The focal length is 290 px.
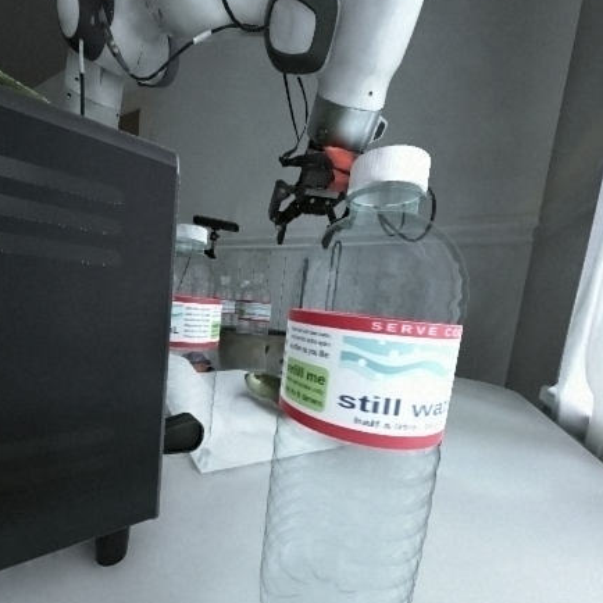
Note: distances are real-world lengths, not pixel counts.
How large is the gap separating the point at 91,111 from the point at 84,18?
0.573 feet

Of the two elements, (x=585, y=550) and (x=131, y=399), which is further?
(x=585, y=550)

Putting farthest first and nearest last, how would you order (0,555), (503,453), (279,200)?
(279,200), (503,453), (0,555)

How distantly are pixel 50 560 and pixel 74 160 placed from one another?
0.613 feet

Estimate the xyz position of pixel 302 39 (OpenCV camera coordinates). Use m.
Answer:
(-0.011, -0.290, 0.382)

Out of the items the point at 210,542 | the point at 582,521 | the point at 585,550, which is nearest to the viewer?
the point at 210,542

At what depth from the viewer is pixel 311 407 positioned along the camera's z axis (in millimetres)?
98

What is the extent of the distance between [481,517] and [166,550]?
220mm

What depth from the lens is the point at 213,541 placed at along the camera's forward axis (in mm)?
144

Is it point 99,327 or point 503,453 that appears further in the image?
point 503,453

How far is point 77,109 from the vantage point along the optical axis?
0.59 meters

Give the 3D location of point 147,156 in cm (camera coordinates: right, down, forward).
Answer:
(-6.7, -5.9, 12.1)

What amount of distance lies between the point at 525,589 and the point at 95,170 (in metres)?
0.29

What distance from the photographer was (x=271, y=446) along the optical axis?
10.29 inches

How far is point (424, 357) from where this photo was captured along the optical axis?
0.10 metres

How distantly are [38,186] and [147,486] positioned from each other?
0.14m

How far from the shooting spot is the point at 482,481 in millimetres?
276

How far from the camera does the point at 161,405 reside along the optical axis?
0.13m

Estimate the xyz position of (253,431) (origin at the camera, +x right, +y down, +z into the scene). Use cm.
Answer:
(-5.4, 14.0, 28.4)

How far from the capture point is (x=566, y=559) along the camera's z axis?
19.6 cm

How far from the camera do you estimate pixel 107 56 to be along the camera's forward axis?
51.5 cm

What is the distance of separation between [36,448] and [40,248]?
7.8 centimetres

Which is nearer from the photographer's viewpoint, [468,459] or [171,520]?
[171,520]
